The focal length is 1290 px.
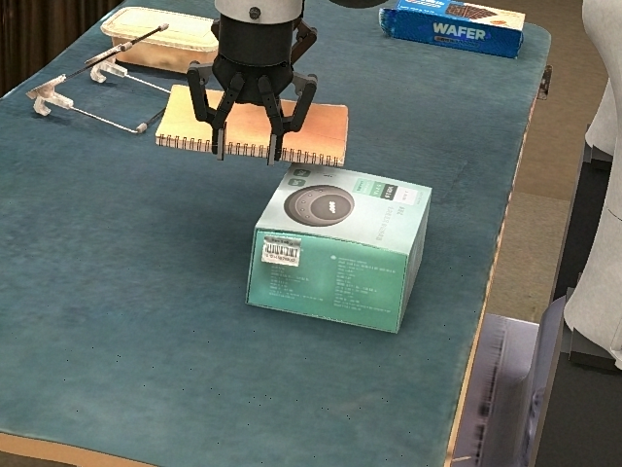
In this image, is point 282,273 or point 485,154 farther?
point 485,154

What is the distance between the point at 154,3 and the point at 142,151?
585 mm

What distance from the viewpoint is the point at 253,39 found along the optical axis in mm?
1277

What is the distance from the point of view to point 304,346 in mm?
1302

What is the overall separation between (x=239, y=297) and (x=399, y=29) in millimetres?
885

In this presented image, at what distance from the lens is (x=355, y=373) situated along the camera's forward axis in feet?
4.165

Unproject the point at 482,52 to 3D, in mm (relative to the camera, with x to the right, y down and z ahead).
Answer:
(281, -297, 2112)

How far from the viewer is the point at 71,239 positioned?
144.7 centimetres

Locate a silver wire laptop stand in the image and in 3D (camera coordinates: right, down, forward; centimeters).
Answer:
(107, 65), at (-29.0, -23.9, 183.5)

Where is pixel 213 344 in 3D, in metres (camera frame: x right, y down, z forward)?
(-0.098, 0.111, 1.289)

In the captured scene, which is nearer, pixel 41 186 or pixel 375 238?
pixel 375 238

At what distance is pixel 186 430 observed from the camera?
116.4 centimetres

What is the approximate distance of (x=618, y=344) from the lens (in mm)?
1319

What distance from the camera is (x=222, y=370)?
4.108 feet

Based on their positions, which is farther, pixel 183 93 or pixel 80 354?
pixel 183 93

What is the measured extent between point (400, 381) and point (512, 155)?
1.949 feet

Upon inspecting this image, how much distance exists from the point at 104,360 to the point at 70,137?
20.17 inches

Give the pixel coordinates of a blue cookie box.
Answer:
(453, 31)

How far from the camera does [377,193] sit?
55.39 inches
